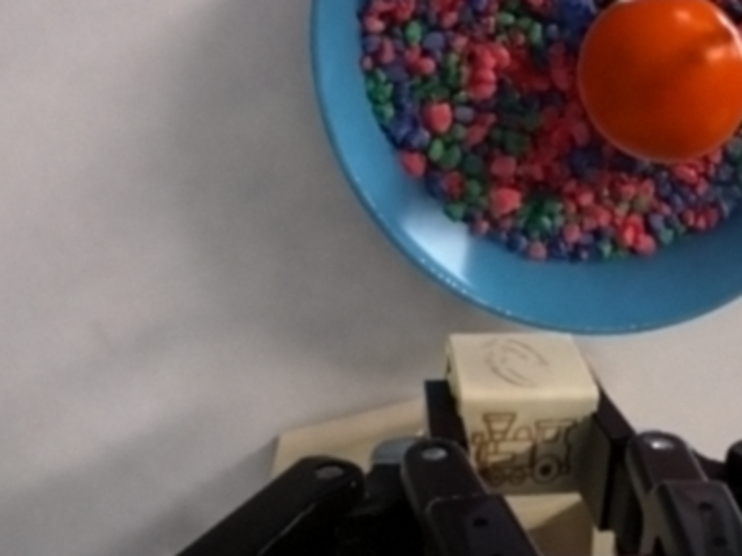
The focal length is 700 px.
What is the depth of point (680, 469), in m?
0.110
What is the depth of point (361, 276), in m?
0.279
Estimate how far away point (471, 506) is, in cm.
9.6
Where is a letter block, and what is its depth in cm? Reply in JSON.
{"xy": [514, 403], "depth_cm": 14.2}
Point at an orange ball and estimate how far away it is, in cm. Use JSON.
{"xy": [679, 55], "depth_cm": 16.1}
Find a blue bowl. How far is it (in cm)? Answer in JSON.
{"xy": [644, 297], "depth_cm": 21.9}
